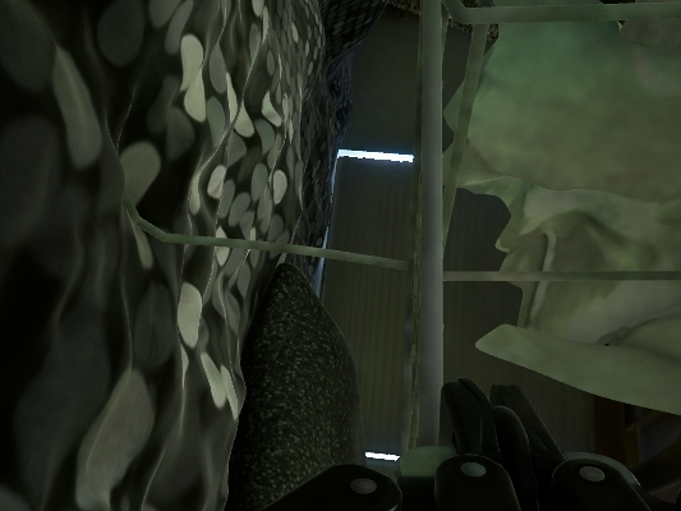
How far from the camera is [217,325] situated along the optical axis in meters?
0.720

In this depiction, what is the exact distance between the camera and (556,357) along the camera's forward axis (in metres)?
0.474

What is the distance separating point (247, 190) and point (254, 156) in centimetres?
3.7

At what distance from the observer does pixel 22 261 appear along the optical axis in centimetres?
29.4

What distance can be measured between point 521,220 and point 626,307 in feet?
0.322

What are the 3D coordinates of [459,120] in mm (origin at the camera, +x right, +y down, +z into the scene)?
(52, -59, 332)

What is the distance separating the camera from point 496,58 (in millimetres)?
387

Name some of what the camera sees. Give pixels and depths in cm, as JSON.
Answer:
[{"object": "white wire shelf rack", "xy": [428, 332], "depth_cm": 18.9}]

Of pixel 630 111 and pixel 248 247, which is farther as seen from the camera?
pixel 248 247

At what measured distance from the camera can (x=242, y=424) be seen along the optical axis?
766mm

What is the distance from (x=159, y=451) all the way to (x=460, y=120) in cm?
29.7

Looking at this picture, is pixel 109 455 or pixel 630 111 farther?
pixel 109 455

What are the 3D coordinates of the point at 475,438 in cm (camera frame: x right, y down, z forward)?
(2.5, 3.3, 13.7)

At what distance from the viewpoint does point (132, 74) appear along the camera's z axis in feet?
1.356

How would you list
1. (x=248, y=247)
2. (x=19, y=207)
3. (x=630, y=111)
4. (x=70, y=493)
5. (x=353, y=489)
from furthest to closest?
(x=248, y=247), (x=630, y=111), (x=70, y=493), (x=19, y=207), (x=353, y=489)

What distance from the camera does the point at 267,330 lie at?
0.837m

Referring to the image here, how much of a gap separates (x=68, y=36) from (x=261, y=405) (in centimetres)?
50.0

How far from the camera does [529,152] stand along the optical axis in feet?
1.407
